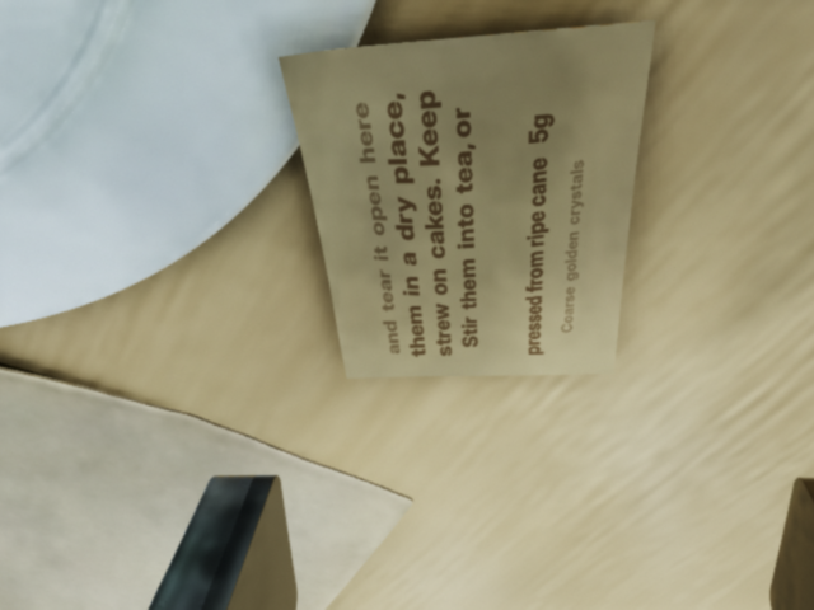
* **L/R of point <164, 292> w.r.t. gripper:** Left
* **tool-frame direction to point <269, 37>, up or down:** Up
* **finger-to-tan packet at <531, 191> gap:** 4.3 cm
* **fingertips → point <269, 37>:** 6.7 cm
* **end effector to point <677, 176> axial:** 3.3 cm
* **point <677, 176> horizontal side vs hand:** Right
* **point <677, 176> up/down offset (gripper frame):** 3.3 cm up
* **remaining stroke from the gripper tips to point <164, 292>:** 3.7 cm
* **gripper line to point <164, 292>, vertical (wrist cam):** 1.2 cm up
